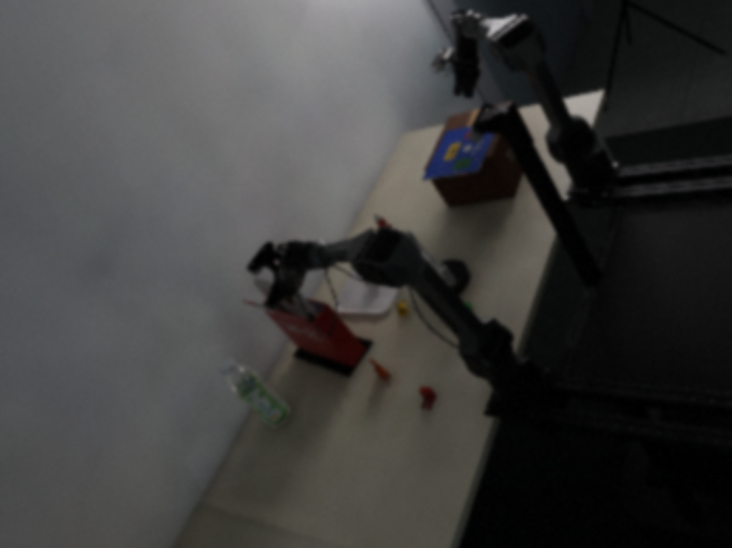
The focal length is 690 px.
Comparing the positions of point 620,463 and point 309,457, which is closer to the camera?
point 309,457

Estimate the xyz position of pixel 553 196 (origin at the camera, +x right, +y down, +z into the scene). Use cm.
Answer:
(36.8, -15.4, 140.0)

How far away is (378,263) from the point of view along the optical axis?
1.223 metres

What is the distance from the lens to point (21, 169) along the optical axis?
139.0 cm

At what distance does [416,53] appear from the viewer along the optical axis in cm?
252.7

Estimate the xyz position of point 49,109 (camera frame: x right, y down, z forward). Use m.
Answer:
(-0.688, -0.357, 1.439)

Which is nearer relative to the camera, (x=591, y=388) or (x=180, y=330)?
(x=591, y=388)

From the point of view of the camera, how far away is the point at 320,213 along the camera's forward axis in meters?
2.094

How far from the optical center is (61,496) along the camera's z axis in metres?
1.442

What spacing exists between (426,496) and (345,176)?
1.105m

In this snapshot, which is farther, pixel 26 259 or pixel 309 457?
pixel 309 457

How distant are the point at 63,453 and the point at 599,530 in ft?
4.603

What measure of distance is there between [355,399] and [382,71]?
121.1cm

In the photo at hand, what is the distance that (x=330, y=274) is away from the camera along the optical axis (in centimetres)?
209.1

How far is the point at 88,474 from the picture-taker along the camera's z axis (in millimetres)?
1491

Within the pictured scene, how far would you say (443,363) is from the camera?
1612mm

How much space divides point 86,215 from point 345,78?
1.033 meters
